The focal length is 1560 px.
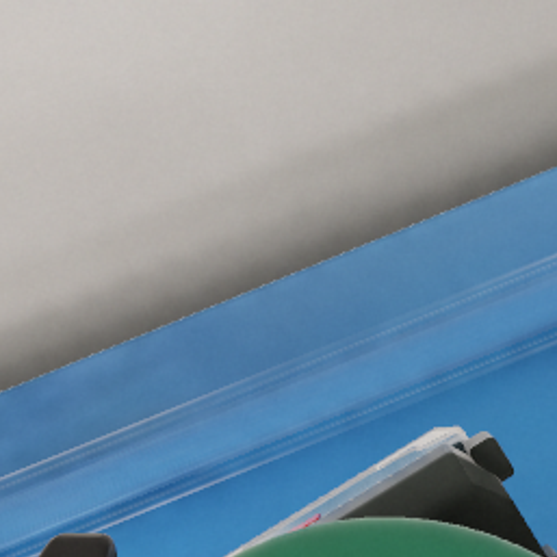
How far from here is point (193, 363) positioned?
22.2 cm

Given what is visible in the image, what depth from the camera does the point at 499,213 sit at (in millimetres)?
220

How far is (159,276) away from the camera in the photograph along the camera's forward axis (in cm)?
26.0

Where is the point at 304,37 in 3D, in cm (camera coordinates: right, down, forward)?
(0.4, -4.0, 26.0)

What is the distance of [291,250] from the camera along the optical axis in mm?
259

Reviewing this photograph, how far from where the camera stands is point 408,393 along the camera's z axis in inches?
9.96

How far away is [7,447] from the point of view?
223 millimetres

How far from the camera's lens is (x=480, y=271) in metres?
0.220

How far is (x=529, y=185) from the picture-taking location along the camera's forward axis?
0.221 metres

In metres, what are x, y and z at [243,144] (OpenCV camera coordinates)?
(-0.006, -0.022, 0.260)

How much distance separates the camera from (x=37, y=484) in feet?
0.736
